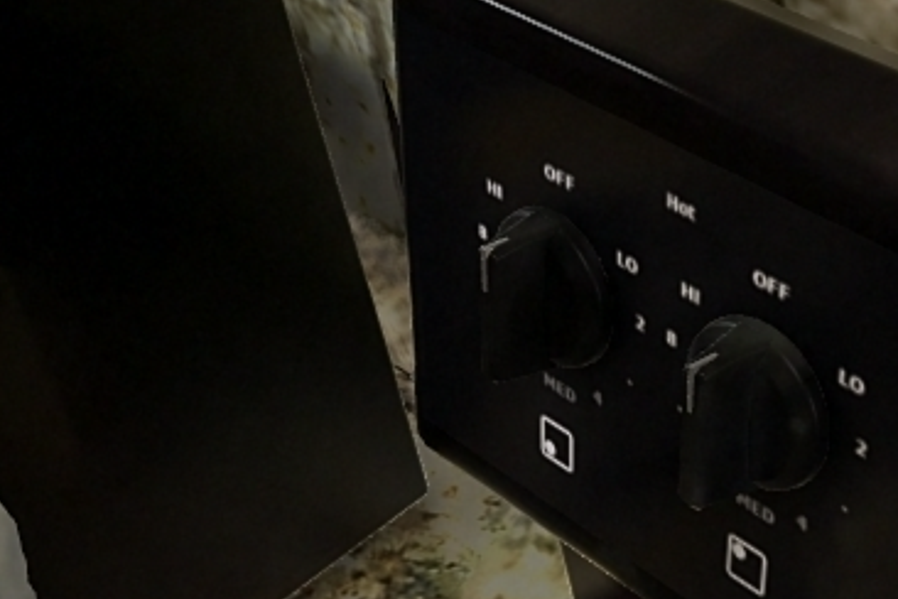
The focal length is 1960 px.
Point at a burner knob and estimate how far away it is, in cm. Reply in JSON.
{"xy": [737, 364], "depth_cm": 44.3}
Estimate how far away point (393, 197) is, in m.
0.822
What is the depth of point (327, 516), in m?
0.805
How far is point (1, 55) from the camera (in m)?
0.611
